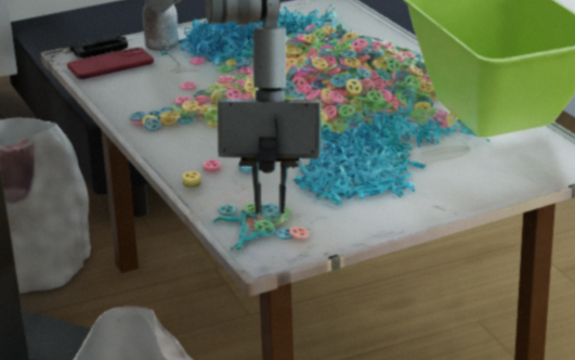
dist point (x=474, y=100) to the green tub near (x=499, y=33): 0.28 metres
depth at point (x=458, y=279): 2.79 metres
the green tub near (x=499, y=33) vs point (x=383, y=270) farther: point (x=383, y=270)
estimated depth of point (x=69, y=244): 2.80 metres
